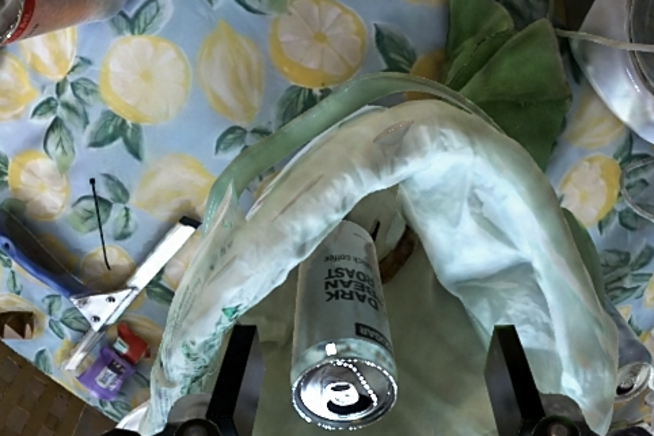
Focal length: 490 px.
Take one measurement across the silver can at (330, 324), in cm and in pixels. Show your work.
Physical span ≈ 5.3 cm
Edge pixels: (294, 324), (389, 324)
Span in the image = 389 - 294 = 95 px
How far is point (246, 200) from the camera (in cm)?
41.9
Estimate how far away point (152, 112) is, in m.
0.38
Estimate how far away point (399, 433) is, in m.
0.30
